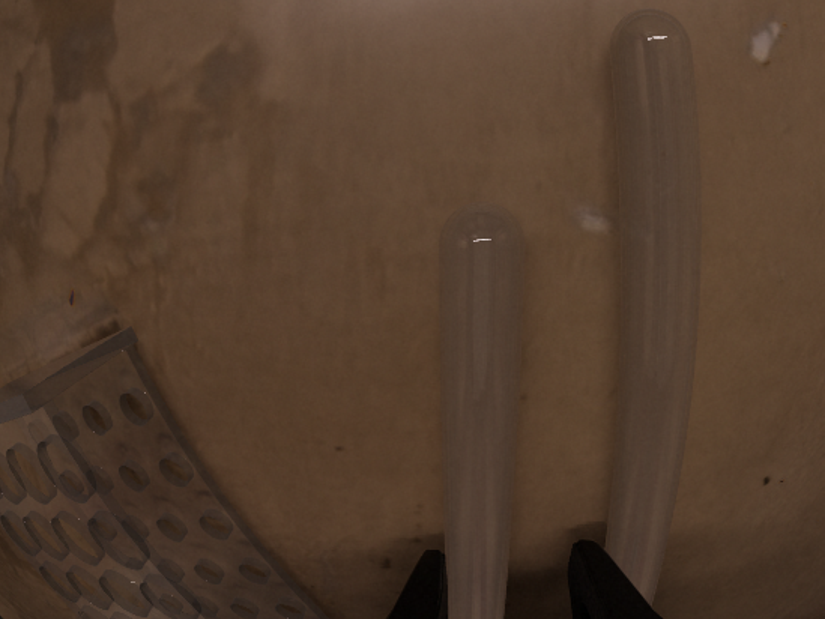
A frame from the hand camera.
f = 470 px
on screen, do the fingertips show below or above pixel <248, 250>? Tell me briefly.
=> The fingertips appear below pixel <248, 250> in the shot.
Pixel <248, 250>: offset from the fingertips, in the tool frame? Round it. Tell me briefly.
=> You'd move 5 cm left, 7 cm up and 1 cm forward.
